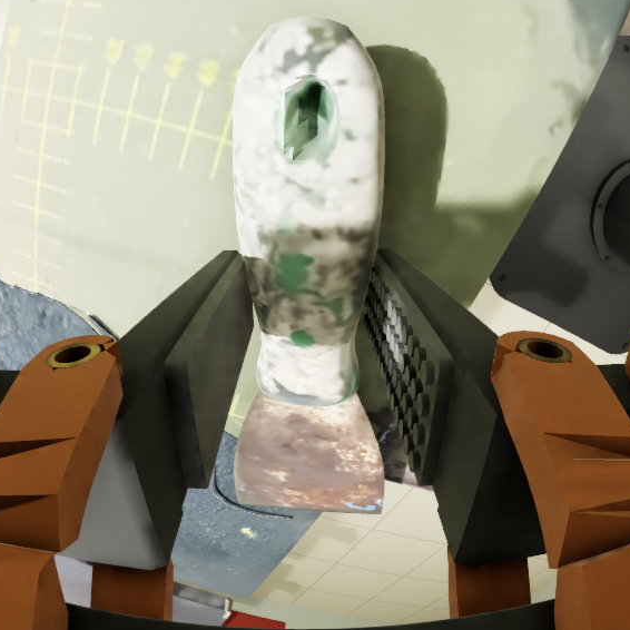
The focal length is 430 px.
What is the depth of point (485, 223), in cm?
11.6
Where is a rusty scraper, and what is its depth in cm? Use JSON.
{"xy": [308, 114], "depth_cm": 7.7}
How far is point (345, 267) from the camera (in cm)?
9.2
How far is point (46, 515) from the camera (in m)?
0.02
